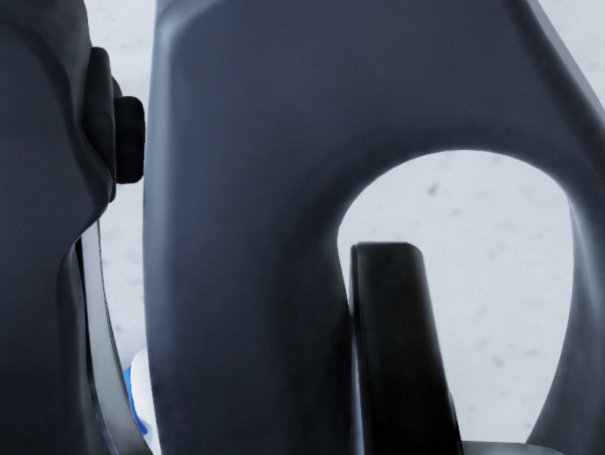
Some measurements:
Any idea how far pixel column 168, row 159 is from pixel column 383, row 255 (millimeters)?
29 mm
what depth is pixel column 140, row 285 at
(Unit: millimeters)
202 mm
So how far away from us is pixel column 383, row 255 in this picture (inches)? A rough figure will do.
4 in
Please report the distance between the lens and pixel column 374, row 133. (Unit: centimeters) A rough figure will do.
7 cm
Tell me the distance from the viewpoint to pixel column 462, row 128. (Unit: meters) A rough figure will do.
0.07 m
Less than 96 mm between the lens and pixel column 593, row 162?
yes
